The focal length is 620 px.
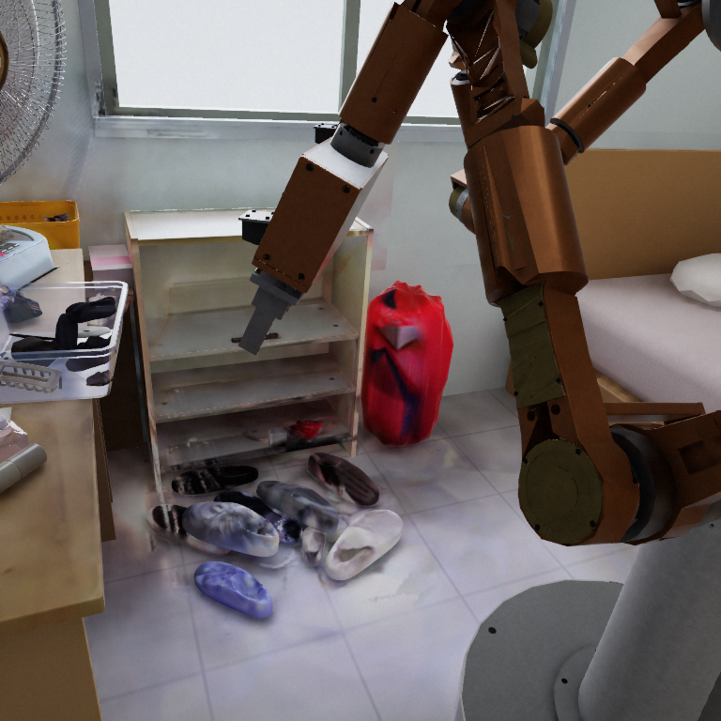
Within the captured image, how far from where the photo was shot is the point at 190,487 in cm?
173.0

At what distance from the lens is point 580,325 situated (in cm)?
35.6

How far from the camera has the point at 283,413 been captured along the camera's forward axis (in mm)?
2009

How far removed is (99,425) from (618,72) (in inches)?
48.21

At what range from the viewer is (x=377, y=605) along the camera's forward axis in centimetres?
144.3

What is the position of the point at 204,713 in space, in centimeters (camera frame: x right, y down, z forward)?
(-29.7, 67.3, 118.7)

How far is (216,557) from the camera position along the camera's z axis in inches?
60.68

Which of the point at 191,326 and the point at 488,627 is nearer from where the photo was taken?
the point at 488,627

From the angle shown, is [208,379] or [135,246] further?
[208,379]

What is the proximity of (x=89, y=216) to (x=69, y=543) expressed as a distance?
1210mm

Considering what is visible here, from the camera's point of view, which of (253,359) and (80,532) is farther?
(253,359)

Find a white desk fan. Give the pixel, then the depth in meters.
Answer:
(20,76), 1.107 meters

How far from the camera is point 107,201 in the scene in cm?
159.3

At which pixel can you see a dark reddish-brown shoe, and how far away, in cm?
(350, 483), 175.1 cm

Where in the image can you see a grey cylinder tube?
[36, 457]

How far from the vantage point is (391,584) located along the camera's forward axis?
1.503 metres

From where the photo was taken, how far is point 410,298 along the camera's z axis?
183.1 centimetres

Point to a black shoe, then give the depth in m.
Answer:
[183, 483], 1.741 m

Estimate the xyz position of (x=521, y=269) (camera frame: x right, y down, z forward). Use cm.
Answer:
(9.1, -5.1, 35.2)

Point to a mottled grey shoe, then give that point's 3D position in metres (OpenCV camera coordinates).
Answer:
(239, 537), at (-0.288, 0.423, 1.490)

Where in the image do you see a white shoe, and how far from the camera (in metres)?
[372, 536], 1.555 metres

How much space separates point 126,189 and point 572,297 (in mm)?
1488

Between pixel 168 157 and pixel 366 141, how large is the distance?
4.280 feet
